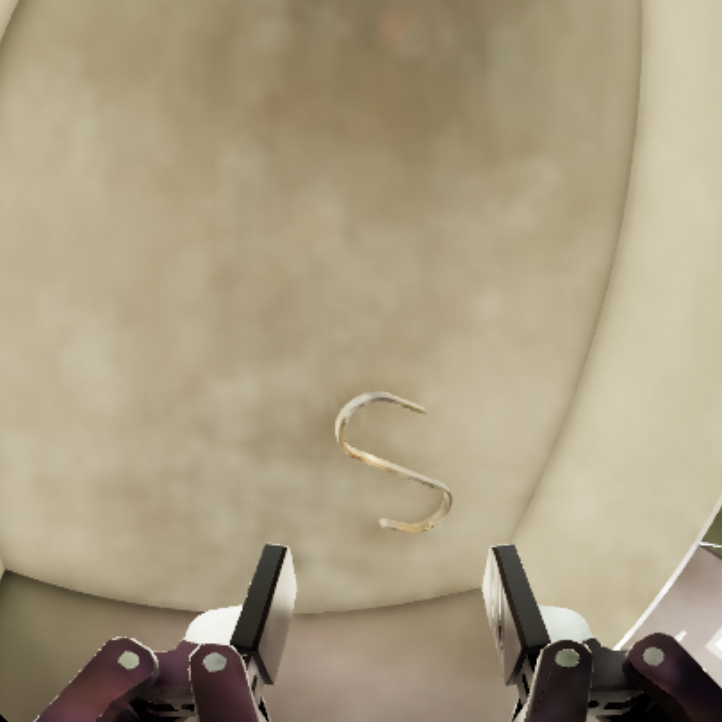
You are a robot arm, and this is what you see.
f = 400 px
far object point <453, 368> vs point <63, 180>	Point <453, 368>.
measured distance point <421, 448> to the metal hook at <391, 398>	3cm.
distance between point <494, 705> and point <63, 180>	24cm.
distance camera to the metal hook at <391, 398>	13cm.
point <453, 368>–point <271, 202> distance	8cm.
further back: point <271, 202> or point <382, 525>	Point <382, 525>.
